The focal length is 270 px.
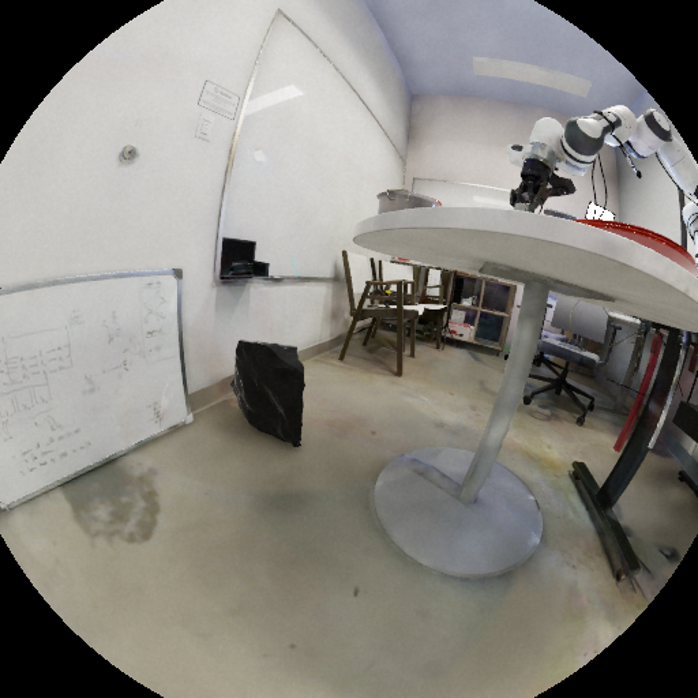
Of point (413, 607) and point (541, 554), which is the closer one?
point (413, 607)

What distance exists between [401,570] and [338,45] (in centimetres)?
271.6

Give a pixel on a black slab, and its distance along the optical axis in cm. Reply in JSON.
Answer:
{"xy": [259, 401], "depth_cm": 94.6}

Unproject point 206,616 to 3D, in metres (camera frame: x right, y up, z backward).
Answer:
(-0.295, -0.554, -0.307)

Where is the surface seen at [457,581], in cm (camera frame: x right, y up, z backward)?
(26.9, -57.8, -46.3)

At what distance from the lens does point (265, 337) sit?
139.0 cm

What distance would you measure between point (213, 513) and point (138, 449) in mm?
423

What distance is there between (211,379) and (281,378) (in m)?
0.459

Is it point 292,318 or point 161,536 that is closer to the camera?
point 161,536

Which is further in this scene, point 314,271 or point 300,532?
point 314,271

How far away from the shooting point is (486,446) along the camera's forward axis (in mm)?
651

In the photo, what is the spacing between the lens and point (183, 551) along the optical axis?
1.469 feet

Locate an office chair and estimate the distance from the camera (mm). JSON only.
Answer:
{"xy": [593, 319], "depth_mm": 1353}

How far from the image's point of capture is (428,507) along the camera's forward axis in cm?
69.6

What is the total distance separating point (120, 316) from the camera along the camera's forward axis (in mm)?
641

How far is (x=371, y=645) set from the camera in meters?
0.310

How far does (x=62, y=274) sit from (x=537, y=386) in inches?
110.80

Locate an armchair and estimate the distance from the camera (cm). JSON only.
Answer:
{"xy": [355, 265], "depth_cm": 194.7}

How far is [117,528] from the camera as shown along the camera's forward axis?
1.384 feet

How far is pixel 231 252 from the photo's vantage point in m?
1.020
